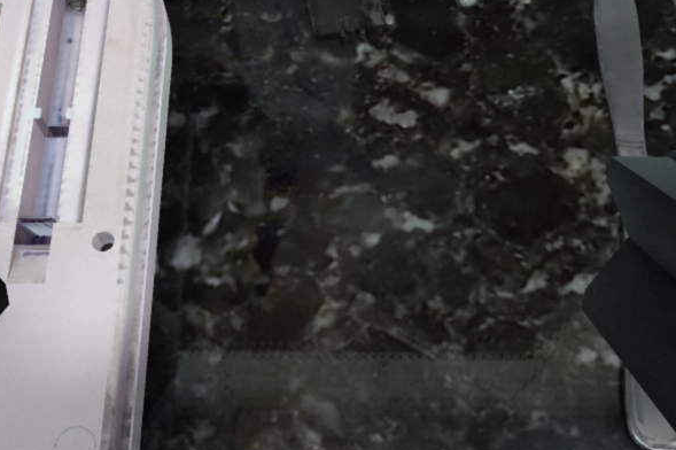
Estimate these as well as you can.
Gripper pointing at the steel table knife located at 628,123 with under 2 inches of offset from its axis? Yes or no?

no

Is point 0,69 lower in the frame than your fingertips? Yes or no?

no

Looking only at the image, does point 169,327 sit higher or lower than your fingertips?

lower

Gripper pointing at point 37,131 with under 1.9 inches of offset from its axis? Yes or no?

no

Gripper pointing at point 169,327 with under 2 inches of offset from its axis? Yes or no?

no

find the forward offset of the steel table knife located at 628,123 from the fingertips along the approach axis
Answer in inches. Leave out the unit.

6.8

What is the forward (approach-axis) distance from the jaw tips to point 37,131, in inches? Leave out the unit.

5.4

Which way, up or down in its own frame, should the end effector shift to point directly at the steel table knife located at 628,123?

down

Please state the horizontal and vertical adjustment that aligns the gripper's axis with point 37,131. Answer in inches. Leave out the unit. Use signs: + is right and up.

[-3.5, -0.8]

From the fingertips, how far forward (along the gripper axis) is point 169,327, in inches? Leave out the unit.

4.6

